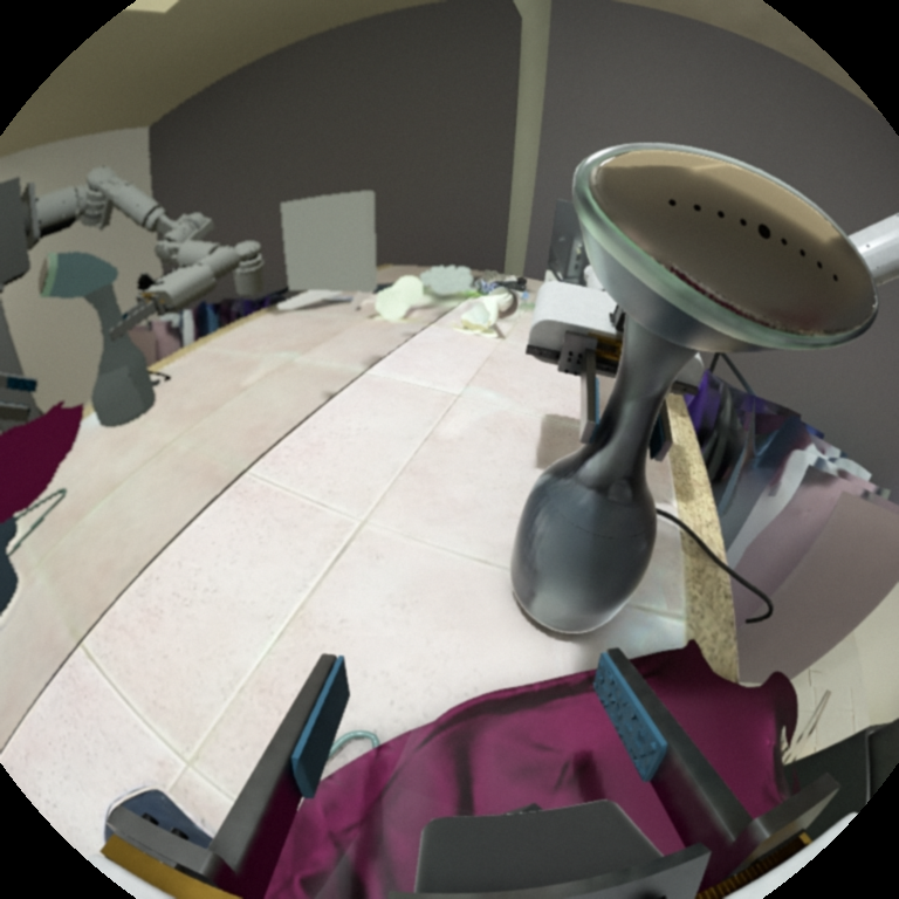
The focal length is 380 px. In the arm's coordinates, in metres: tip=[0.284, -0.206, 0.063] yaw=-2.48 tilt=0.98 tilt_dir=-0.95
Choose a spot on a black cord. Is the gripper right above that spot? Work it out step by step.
Black cord: pixel (670, 517)
Where the gripper would land: (452, 727)
Offset right in the image ~ 0.234 m
Offset up in the image ~ 0.188 m
Image right, in the arm's axes = (cos(yaw), sin(yaw)) = (cos(-2.48), sin(-2.48)) = (-0.789, -0.614)
Image up, in the arm's axes = (-sin(yaw), cos(yaw)) = (0.614, -0.789)
Move = offset right * image right + offset up * image up = 0.234 * (-0.789, -0.614) + 0.188 * (0.614, -0.789) = (-0.069, -0.292) m
Target = tip + move = (0.284, -0.206) + (-0.069, -0.292) = (0.215, -0.498) m
Distance to move = sqrt((-0.069)**2 + (-0.292)**2) = 0.300 m
Lined up (within 0.02 m)? 0.300 >= 0.02, so no
